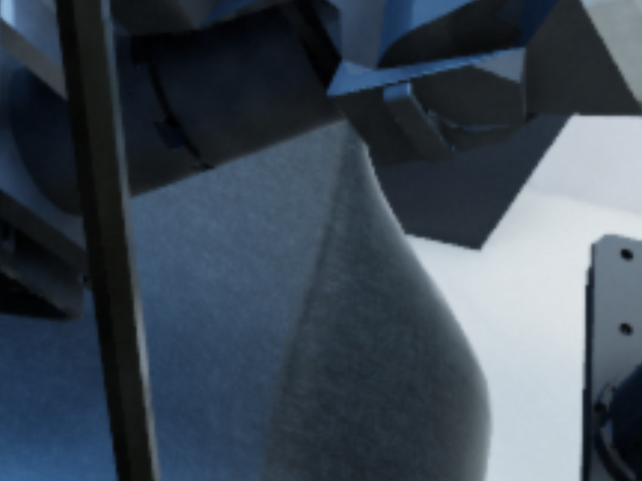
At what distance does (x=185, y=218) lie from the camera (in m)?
0.643

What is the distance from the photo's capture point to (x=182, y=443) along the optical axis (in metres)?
0.586

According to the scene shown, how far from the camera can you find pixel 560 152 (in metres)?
1.692

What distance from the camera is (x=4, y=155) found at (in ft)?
1.442

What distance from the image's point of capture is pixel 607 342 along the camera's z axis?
0.652 m

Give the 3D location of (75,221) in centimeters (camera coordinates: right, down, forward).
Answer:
(-8.3, -0.7, 46.9)

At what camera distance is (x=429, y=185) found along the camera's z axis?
4.059 feet

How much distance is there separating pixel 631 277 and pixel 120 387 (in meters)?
0.582

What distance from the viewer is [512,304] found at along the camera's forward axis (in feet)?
4.247

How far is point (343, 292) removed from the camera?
0.655 m

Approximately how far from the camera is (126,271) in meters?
0.107

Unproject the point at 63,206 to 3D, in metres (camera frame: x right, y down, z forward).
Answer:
(-0.085, -0.011, 0.460)

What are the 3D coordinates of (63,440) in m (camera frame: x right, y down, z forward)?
(-0.107, 0.084, 0.574)
